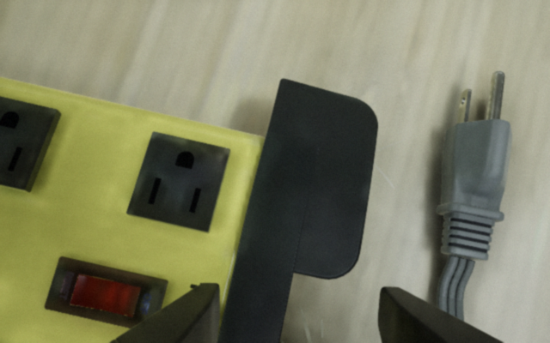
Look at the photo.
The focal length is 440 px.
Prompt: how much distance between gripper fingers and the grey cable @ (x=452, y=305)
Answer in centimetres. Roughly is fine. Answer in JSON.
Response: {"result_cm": 9}

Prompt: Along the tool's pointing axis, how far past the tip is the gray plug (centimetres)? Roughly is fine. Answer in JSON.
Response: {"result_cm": 6}

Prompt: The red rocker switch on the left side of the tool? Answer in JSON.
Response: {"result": true}

